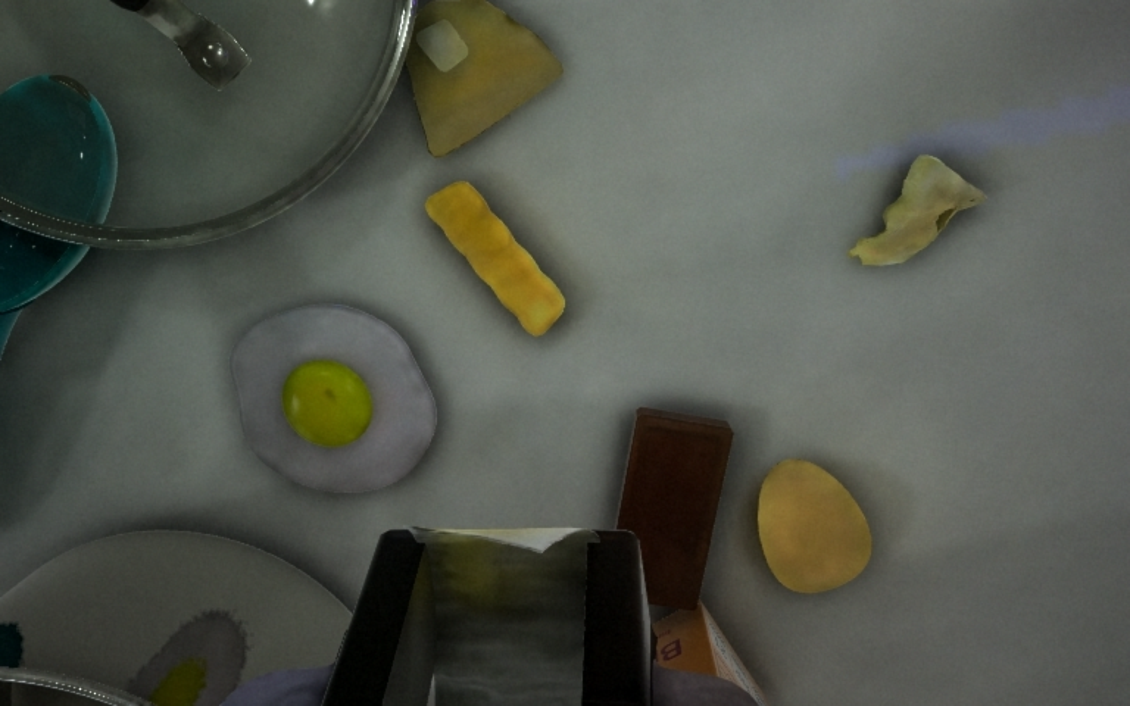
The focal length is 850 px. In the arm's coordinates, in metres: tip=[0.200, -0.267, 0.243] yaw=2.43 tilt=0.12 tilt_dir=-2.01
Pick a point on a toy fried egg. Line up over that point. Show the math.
Toy fried egg: pixel (306, 402)
Where the gripper would land: (557, 335)
Error right in the image ≈ -0.083 m
Error up in the image ≈ -0.020 m
Image right, in the arm's axes = (cos(yaw), sin(yaw)) = (cos(2.43), sin(2.43)) = (-0.757, 0.653)
Image up, in the arm's axes = (-sin(yaw), cos(yaw)) = (-0.653, -0.757)
Move = error right × image right + error up × image up = -0.083 × (-0.757, 0.653) + (-0.020) × (-0.653, -0.757) = (0.076, -0.039) m
Target = tip + move = (0.200, -0.267) + (0.076, -0.039) = (0.276, -0.306) m
Distance to move = √(0.076² + (-0.039)²) = 0.085 m
Lined up already (within 0.02 m)? 0.085 ≥ 0.02, so no
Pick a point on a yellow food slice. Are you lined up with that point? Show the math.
Yellow food slice: pixel (817, 525)
Where the gripper would land: (557, 335)
Error right in the image ≈ 0.088 m
Error up in the image ≈ -0.063 m
Image right, in the arm's axes = (cos(yaw), sin(yaw)) = (cos(2.43), sin(2.43)) = (-0.757, 0.653)
Image up, in the arm's axes = (-sin(yaw), cos(yaw)) = (-0.653, -0.757)
Move = error right × image right + error up × image up = 0.088 × (-0.757, 0.653) + (-0.063) × (-0.653, -0.757) = (-0.025, 0.105) m
Target = tip + move = (0.200, -0.267) + (-0.025, 0.105) = (0.175, -0.162) m
Distance to move = √((-0.025)² + 0.105²) = 0.108 m
Lined up (within 0.02 m)? 0.108 ≥ 0.02, so no
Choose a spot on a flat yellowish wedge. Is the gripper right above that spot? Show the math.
Flat yellowish wedge: pixel (461, 49)
Where the gripper would land: (557, 335)
Error right in the image ≈ -0.029 m
Error up in the image ≈ 0.091 m
Image right, in the arm's axes = (cos(yaw), sin(yaw)) = (cos(2.43), sin(2.43)) = (-0.757, 0.653)
Image up, in the arm's axes = (-sin(yaw), cos(yaw)) = (-0.653, -0.757)
Move = error right × image right + error up × image up = -0.029 × (-0.757, 0.653) + 0.091 × (-0.653, -0.757) = (-0.037, -0.088) m
Target = tip + move = (0.200, -0.267) + (-0.037, -0.088) = (0.163, -0.355) m
Distance to move = √((-0.037)² + (-0.088)²) = 0.095 m
Lined up (within 0.02 m)? 0.095 ≥ 0.02, so no
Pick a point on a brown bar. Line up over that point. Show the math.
Brown bar: pixel (679, 444)
Where the gripper would land: (557, 335)
Error right in the image ≈ 0.040 m
Error up in the image ≈ -0.034 m
Image right, in the arm's axes = (cos(yaw), sin(yaw)) = (cos(2.43), sin(2.43)) = (-0.757, 0.653)
Image up, in the arm's axes = (-sin(yaw), cos(yaw)) = (-0.653, -0.757)
Move = error right × image right + error up × image up = 0.040 × (-0.757, 0.653) + (-0.034) × (-0.653, -0.757) = (-0.008, 0.052) m
Target = tip + move = (0.200, -0.267) + (-0.008, 0.052) = (0.192, -0.215) m
Distance to move = √((-0.008)² + 0.052²) = 0.053 m
Lined up already (within 0.02 m)? 0.053 ≥ 0.02, so no
